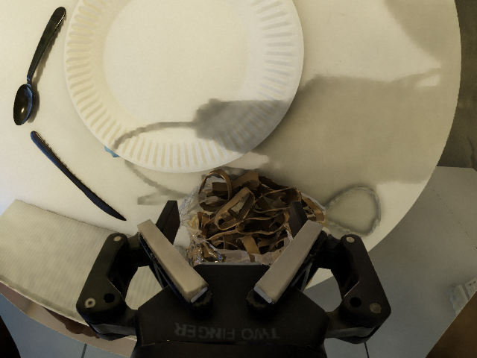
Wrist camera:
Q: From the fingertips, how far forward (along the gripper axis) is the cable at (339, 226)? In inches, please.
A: around 3.4 inches
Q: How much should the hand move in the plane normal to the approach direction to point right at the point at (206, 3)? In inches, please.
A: 0.9 inches left / 6.4 inches up
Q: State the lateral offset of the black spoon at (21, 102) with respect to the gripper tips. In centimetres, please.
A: 26.9 centimetres left
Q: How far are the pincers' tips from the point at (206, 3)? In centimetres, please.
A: around 16.9 centimetres
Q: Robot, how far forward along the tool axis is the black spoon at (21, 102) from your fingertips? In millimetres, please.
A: around 50 millimetres
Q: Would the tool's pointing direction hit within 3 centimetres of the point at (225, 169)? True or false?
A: true
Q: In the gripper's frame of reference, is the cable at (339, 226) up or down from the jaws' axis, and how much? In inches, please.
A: 3.7 inches down
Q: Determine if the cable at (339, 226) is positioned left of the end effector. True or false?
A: false
